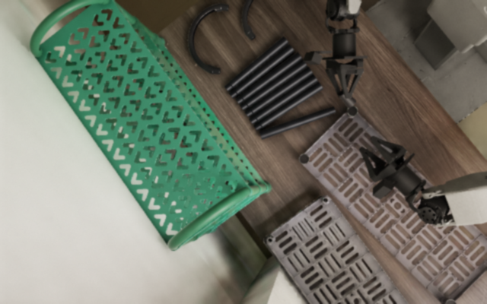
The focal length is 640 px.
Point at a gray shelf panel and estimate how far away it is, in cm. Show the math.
Pixel: (291, 270)
Opposite edges: (303, 294), (367, 247)
Apparent span = √((367 - 303)² + (294 - 247)²) = 79 px
True span ≈ 20.5 cm
Distance from the camera = focal length · true span / apparent span = 640 · 20.5 / 79 = 166.1 cm
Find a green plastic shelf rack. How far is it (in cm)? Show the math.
Pixel: (227, 201)
Opposite edges: (64, 3), (223, 221)
Apparent span = √((223 - 64)² + (221 - 3)²) = 270 px
True span ≈ 53.3 cm
Distance from the camera = focal length · true span / apparent span = 640 · 53.3 / 270 = 126.3 cm
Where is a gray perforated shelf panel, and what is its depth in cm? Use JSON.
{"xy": [340, 197], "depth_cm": 169.7}
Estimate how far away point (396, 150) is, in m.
1.51
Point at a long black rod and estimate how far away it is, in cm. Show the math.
Pixel: (258, 126)
Opposite edges: (255, 128), (321, 85)
Apparent span = √((321 - 255)² + (128 - 85)²) = 79 px
True span ≈ 21.0 cm
Distance from the camera = focal length · true span / apparent span = 640 · 21.0 / 79 = 170.1 cm
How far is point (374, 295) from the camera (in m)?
1.64
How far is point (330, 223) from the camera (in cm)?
165.5
